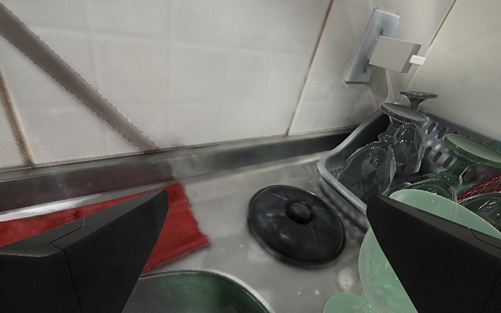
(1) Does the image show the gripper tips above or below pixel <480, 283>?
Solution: Above
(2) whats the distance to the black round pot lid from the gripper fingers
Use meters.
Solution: 0.223 m
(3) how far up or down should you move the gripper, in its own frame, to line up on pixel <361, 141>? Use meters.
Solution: Down 0.073 m
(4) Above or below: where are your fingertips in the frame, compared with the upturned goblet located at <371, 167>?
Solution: Below
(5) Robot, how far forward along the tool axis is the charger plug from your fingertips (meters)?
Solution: 0.328 m
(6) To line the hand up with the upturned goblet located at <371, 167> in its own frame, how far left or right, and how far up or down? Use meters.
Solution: Right 0.176 m, down 0.083 m
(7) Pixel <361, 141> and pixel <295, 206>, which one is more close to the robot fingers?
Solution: Pixel <295, 206>
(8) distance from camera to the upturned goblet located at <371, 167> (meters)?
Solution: 0.370 m
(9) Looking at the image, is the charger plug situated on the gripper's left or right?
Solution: Right
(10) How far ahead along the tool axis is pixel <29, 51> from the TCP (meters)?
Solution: 0.127 m
